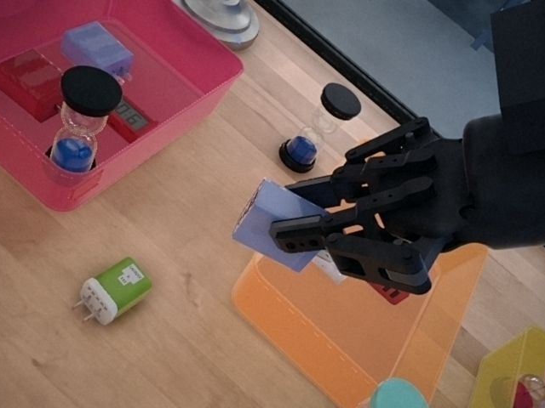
Input: whether the lavender plug adapter at (111, 52) is farther from the viewer than the point at (473, 206)
Return a boolean.
Output: True
Input: What's the range from the camera to the hourglass at (301, 160) (mm)?
Output: 592 mm.
Input: What depth does the camera see the point at (241, 382) at (mm)?
Output: 424 mm.
Input: Estimate the camera's range to the red plug adapter at (33, 70). (Unit: mm)
Output: 466 mm.
Input: Is it the case that the point at (254, 366) lies farther from the camera than the point at (297, 95)? Return a boolean.
Output: False
Input: Judging from the image, how far is the hourglass at (301, 160) from the lavender plug adapter at (111, 52) (mm)?
Output: 233 mm.
